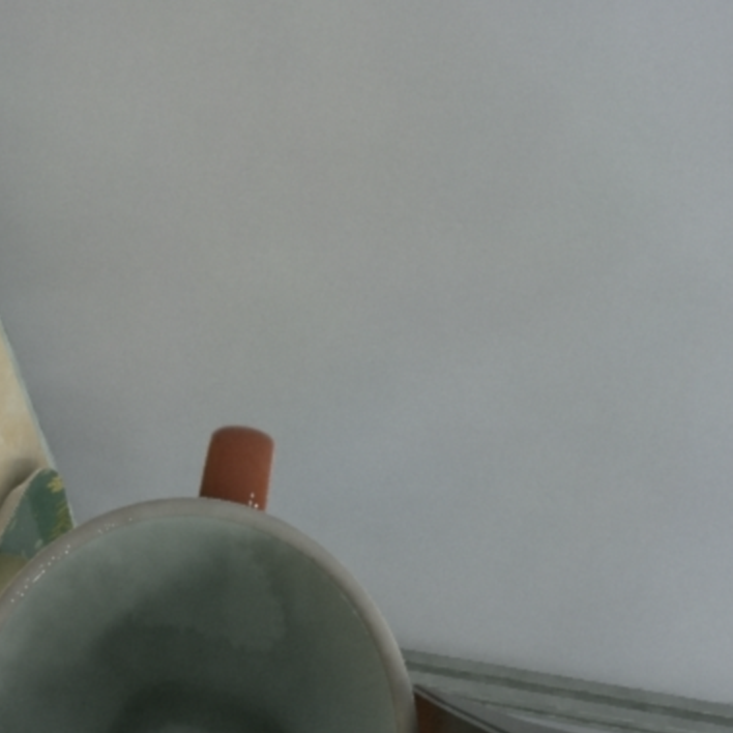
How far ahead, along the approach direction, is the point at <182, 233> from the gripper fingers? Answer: Estimated 0.403 metres.
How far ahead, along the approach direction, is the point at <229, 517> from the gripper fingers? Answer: Estimated 0.015 metres.
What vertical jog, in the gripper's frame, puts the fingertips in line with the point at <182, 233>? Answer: Move 0.080 metres down.
